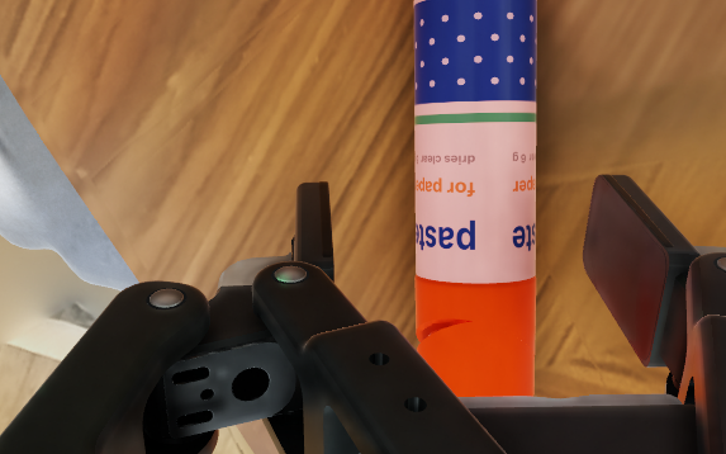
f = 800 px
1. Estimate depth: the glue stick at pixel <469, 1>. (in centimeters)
17.0 cm.
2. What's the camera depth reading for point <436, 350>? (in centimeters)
18.2 cm.
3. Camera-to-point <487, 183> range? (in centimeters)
17.4 cm.
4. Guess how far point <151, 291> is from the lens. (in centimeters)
11.9 cm.
